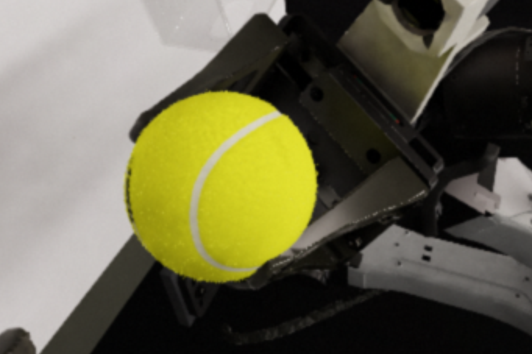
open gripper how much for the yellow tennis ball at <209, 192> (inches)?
2.4 inches wide.

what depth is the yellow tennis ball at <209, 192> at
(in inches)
The depth is 6.2 inches.

